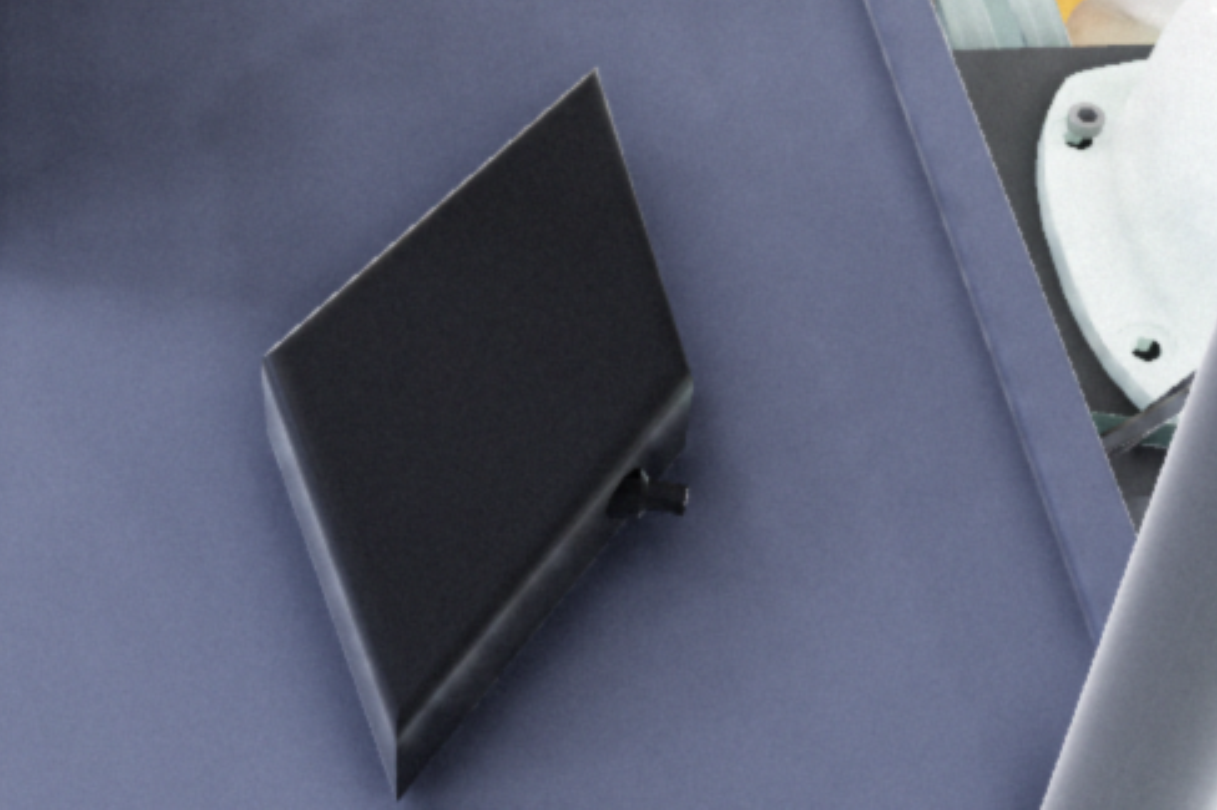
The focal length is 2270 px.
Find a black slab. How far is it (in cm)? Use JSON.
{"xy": [382, 424], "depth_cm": 42.3}
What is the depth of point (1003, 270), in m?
0.50
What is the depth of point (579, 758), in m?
0.41
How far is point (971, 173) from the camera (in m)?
0.52
